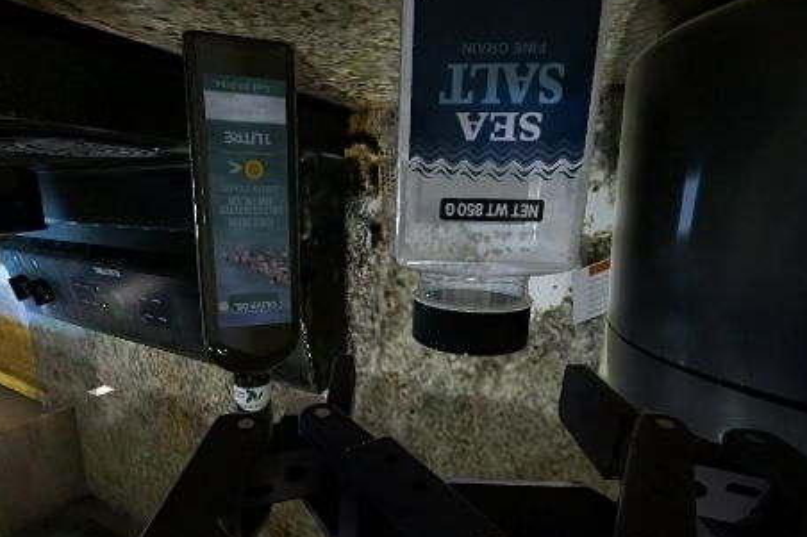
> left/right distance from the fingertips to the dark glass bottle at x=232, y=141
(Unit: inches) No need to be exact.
Left: 5 in.
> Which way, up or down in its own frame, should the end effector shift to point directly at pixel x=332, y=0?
Up.
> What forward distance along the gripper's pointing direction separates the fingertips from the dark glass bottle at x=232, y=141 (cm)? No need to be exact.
17 cm.
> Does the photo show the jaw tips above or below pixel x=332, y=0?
Below.
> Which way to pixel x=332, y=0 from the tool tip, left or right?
Left.
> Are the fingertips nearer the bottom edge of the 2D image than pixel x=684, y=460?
No.
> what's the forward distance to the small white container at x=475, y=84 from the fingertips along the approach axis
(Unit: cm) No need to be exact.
2 cm.
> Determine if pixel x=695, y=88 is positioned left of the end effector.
No.
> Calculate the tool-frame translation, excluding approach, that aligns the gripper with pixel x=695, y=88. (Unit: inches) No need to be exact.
Right: 4 in, up: 4 in.
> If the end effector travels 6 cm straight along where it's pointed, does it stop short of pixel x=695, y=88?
No.
